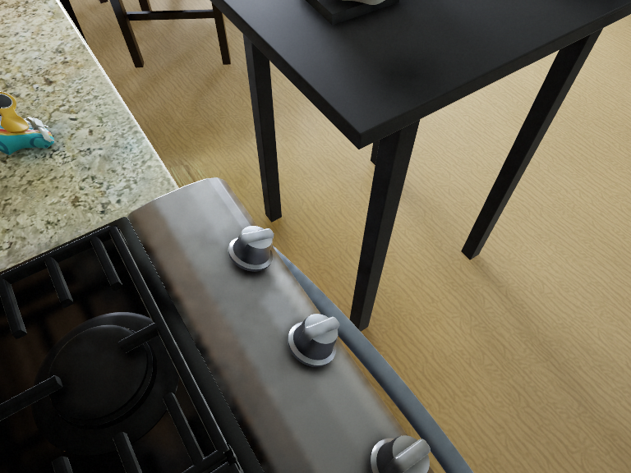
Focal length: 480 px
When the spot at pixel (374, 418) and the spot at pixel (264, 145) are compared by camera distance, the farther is the spot at pixel (264, 145).
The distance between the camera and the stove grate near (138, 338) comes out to 43.1 cm.
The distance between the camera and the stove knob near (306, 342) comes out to 43.4 cm.
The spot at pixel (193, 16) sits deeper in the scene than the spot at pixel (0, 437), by 159.0 cm.
